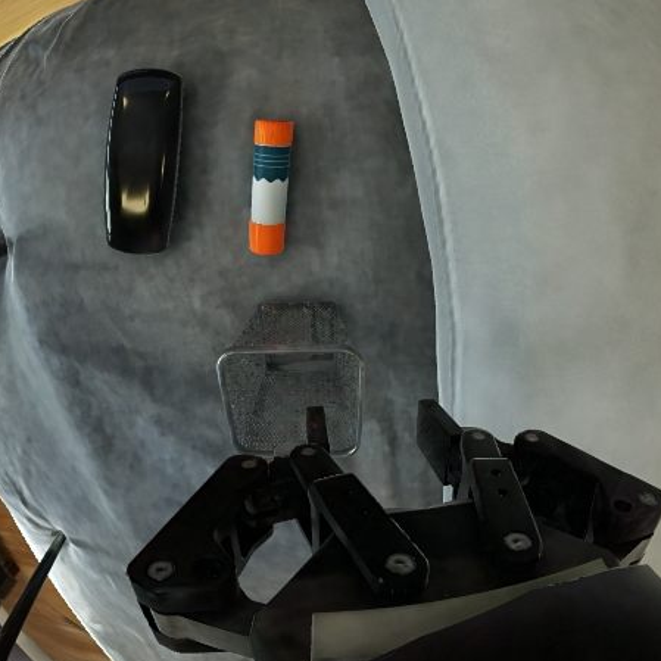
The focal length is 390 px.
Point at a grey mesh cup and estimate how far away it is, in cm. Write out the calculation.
Position in the image: (298, 348)
Opposite edges: (217, 379), (364, 379)
Apparent size = 364 - 217 = 147 px
Actual size: about 9.8 cm
Distance = focal length * actual size / apparent size = 390 * 9.8 / 147 = 26.0 cm
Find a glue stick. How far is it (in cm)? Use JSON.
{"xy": [274, 155], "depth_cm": 25.6}
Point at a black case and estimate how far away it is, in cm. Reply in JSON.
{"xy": [137, 196], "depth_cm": 28.0}
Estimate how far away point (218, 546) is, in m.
0.077
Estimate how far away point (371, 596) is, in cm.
6.3
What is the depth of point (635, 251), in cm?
11.5
